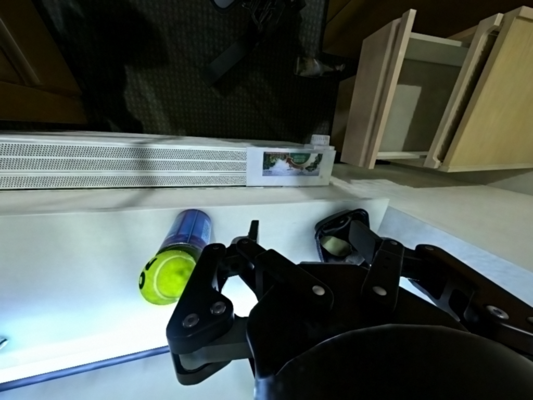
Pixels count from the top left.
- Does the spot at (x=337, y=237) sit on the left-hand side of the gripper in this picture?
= no
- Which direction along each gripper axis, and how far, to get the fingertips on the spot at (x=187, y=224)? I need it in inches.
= 6.9 to the left, 2.0 down and 3.8 forward
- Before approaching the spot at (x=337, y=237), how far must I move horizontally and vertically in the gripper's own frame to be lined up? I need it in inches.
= 5.7 to the right and 5.7 down
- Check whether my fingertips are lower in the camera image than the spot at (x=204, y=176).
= yes
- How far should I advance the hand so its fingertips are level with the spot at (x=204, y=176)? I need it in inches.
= 12.7
